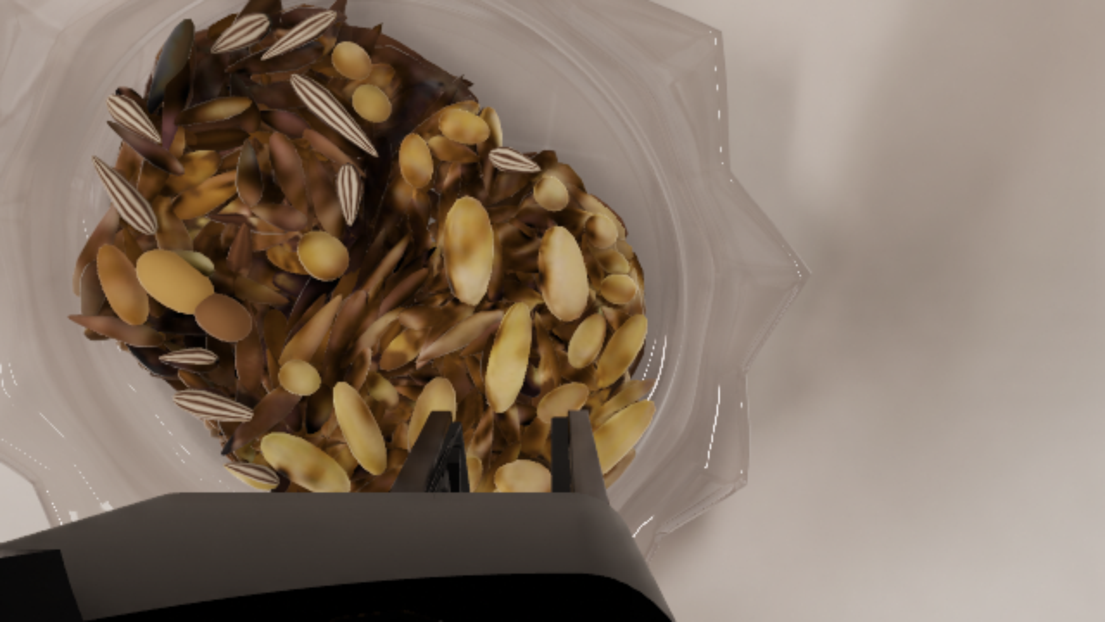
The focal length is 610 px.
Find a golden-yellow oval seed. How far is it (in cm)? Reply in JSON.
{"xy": [467, 228], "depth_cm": 14.2}
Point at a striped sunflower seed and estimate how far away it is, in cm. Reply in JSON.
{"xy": [133, 201], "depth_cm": 14.2}
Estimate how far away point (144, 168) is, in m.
0.142
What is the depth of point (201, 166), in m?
0.143
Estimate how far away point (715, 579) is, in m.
0.204
